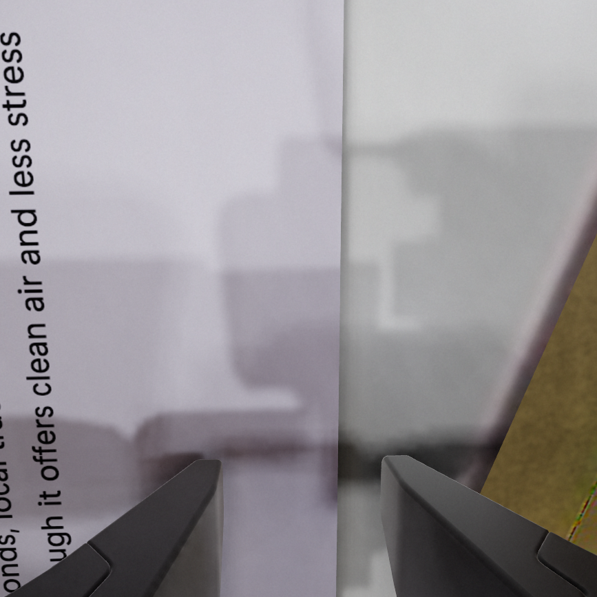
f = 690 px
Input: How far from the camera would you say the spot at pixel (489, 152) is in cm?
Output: 11.3
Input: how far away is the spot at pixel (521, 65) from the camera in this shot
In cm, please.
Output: 11.0
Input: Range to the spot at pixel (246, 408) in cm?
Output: 11.5
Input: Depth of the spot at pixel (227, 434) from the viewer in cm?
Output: 11.6
